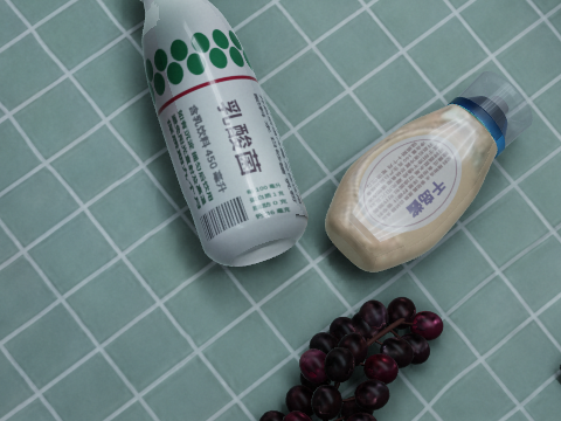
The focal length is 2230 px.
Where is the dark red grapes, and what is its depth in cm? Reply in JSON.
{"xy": [351, 340], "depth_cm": 139.0}
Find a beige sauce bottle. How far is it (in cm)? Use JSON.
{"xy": [369, 206], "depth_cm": 140.5}
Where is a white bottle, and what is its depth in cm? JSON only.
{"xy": [195, 35], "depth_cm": 139.5}
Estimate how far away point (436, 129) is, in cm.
143.2
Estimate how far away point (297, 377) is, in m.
1.41
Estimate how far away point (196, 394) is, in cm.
139.0
